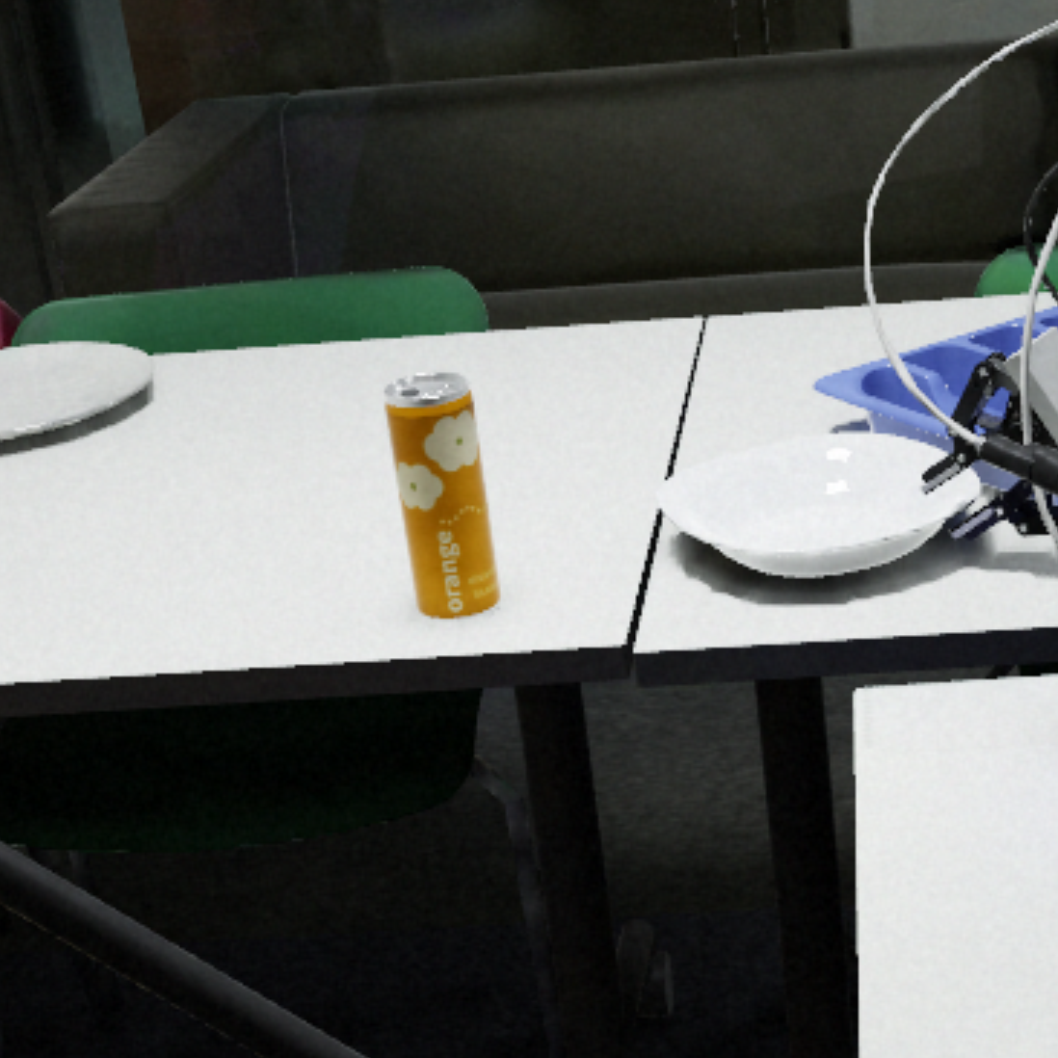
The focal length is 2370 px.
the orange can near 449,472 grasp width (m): 0.06
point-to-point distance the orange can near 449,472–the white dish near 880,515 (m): 0.32
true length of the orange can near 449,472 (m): 0.16
